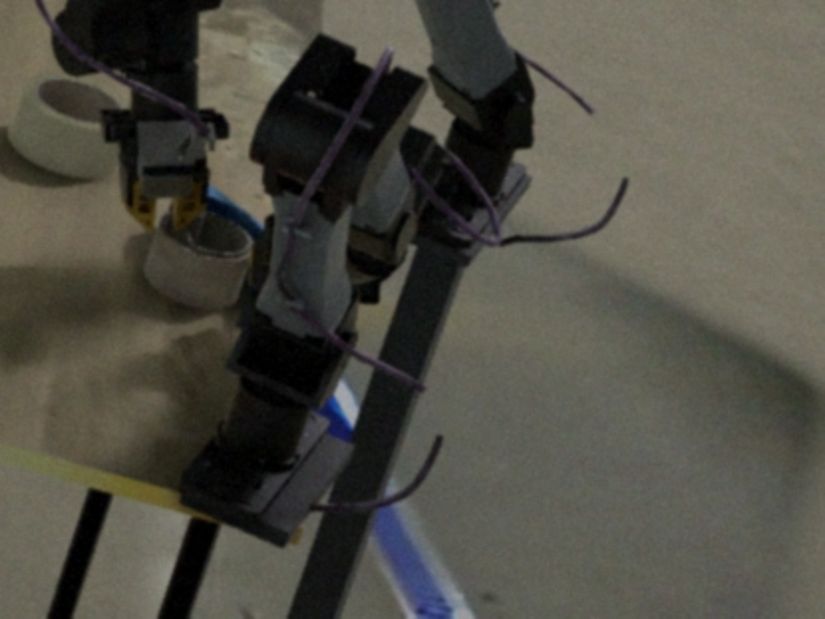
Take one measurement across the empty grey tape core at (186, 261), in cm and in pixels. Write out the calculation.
Real size ~ 8.2 cm
Opposite edges: (151, 245), (240, 286)
Apparent size = sqrt((240 - 151)**2 + (286 - 245)**2) = 98 px
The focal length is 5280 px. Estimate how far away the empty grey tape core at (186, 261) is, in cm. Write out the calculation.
Distance from the camera = focal length * real size / apparent size = 5280 * 8.2 / 98 = 441.8 cm
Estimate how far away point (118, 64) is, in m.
4.334
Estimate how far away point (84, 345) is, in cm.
431.2
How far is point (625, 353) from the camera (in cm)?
630.9
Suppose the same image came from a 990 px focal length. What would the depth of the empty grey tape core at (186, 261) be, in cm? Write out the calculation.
Distance from the camera = focal length * real size / apparent size = 990 * 8.2 / 98 = 82.8 cm
